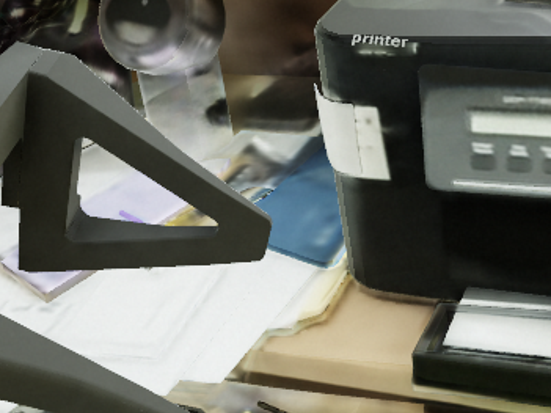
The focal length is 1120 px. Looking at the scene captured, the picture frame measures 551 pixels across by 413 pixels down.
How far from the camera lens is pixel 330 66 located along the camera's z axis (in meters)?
0.648

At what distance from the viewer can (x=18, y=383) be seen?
0.732 feet

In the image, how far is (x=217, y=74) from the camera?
903 mm

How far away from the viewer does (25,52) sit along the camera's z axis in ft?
1.040

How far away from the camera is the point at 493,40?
0.595 metres

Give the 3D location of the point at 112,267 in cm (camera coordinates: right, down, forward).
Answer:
(-4.9, 1.8, 33.4)

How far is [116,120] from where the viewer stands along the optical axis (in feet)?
1.015

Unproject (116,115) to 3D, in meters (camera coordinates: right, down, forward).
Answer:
(-0.044, -0.025, 0.311)

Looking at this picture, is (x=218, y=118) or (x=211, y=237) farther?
(x=218, y=118)

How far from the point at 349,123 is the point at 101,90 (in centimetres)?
35.5

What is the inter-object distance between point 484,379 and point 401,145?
0.468 ft

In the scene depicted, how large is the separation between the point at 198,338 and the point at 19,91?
42.1cm

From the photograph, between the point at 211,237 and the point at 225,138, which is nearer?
the point at 211,237

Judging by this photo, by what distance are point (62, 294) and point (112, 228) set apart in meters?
0.455

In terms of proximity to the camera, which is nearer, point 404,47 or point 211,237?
point 211,237

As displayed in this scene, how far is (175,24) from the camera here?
845 millimetres

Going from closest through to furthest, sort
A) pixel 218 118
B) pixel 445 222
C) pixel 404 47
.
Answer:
1. pixel 404 47
2. pixel 445 222
3. pixel 218 118

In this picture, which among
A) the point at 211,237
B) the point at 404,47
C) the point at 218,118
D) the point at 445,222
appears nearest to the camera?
the point at 211,237

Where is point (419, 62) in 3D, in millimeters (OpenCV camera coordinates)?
(80, -80, 618)

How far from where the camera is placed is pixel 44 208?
0.328 metres

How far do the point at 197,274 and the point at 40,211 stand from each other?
0.437 m

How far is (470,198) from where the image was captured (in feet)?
2.130

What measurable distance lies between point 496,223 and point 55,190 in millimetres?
379
